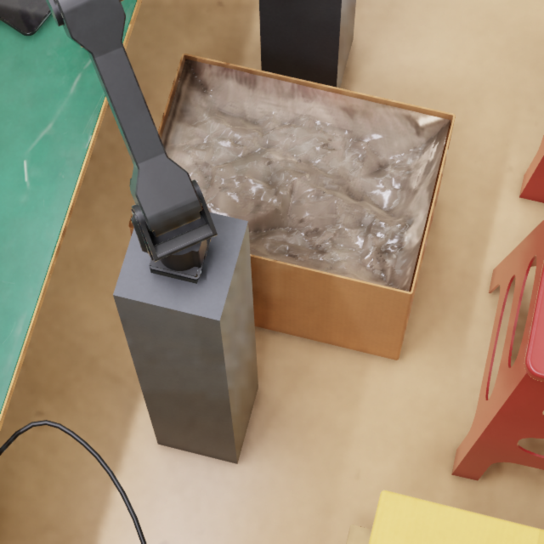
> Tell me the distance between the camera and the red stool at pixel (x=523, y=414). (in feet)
Around 7.8ft.
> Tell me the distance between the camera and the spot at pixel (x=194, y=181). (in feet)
Around 6.3ft.
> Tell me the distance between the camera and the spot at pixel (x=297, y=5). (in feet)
Around 8.6ft.
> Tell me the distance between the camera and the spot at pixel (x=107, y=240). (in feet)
Around 9.3ft.
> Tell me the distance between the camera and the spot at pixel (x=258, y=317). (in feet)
Around 8.9ft.
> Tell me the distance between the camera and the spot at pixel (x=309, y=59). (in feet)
Around 9.1ft.
